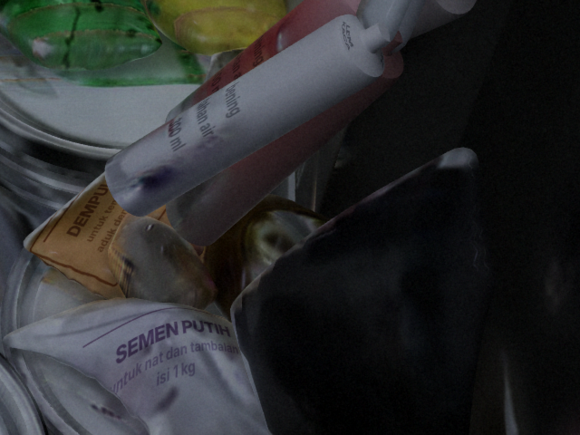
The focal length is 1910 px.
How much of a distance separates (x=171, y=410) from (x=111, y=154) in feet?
0.880

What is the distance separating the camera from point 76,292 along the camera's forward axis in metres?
1.484

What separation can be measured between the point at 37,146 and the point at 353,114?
14.68 inches

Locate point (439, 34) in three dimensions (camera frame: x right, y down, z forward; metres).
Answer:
(0.114, -0.140, 1.467)

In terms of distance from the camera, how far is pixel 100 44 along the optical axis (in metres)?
1.589

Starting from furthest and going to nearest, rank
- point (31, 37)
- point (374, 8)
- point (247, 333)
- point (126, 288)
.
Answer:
point (31, 37), point (126, 288), point (247, 333), point (374, 8)

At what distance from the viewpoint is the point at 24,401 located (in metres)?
1.396

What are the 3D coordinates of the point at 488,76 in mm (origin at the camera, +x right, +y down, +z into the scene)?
(172, -122, 1655)

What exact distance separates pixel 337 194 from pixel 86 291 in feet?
0.794

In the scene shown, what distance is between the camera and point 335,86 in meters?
1.218

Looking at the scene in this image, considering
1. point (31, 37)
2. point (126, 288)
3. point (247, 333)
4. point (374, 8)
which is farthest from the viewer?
point (31, 37)

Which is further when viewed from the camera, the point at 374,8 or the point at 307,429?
the point at 307,429

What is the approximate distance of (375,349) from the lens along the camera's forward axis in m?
1.260

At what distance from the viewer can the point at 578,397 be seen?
1.561 m

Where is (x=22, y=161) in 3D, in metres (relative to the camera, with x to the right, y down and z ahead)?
(-0.223, -0.046, 1.597)

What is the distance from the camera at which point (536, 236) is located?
1603 mm

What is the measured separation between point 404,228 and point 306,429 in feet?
0.580

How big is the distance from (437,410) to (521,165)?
0.412 m

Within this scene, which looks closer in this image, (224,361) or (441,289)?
(441,289)

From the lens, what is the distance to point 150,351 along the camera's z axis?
138.7cm

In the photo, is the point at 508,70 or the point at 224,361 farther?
the point at 508,70

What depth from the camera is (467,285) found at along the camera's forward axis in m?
1.218

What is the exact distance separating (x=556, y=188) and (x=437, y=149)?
0.355ft
